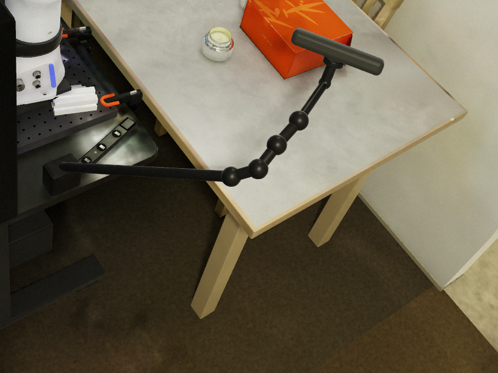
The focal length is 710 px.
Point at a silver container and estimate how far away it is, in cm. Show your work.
Pixel: (218, 39)
Edges: (212, 61), (222, 27)
Span in pixels = sqrt((222 - 212)^2 + (61 - 27)^2) = 35 px
Physical span ≈ 9.1 cm
Distance from the camera = focal length * physical span / span in pixels = 710 * 9.1 / 35 = 184.6 cm
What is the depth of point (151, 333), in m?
2.095
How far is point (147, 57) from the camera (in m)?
1.765
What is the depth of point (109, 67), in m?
2.739
